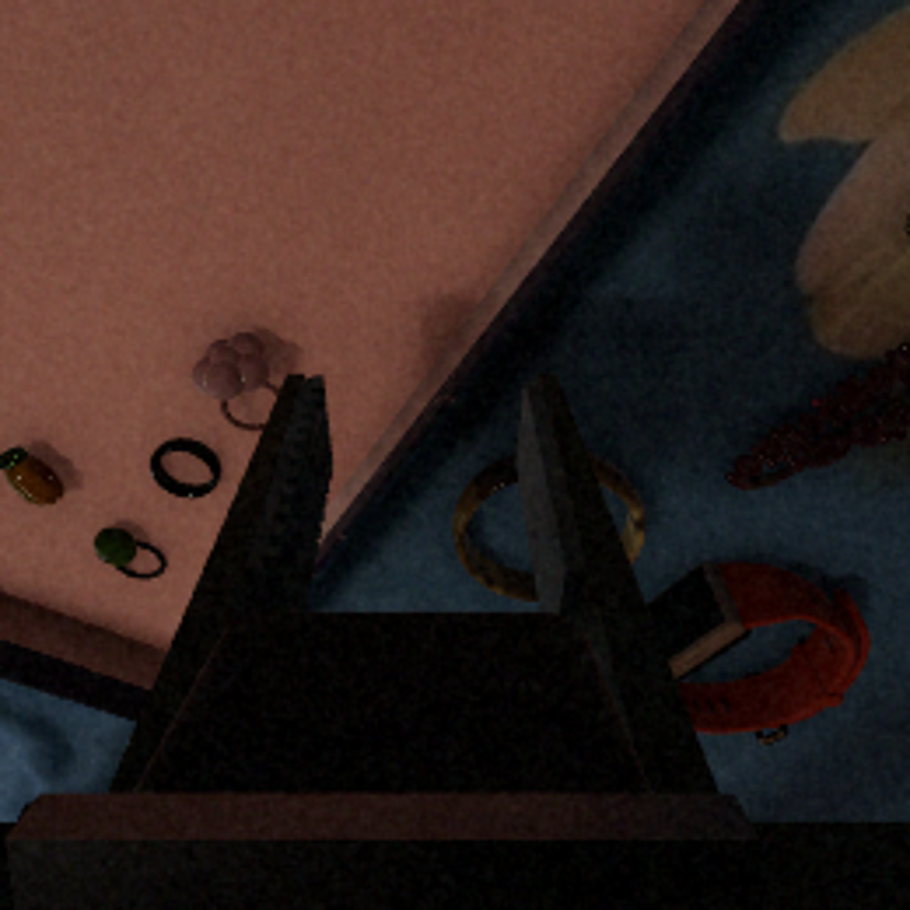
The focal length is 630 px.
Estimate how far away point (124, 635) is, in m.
0.247
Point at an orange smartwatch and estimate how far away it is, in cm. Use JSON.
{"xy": [680, 624], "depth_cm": 21.2}
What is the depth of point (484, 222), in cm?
15.6
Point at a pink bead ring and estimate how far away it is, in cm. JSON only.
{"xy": [232, 362], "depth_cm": 16.4}
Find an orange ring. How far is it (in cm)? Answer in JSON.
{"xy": [50, 484], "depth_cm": 19.5}
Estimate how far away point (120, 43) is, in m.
0.137
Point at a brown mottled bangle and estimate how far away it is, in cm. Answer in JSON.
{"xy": [502, 477], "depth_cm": 18.9}
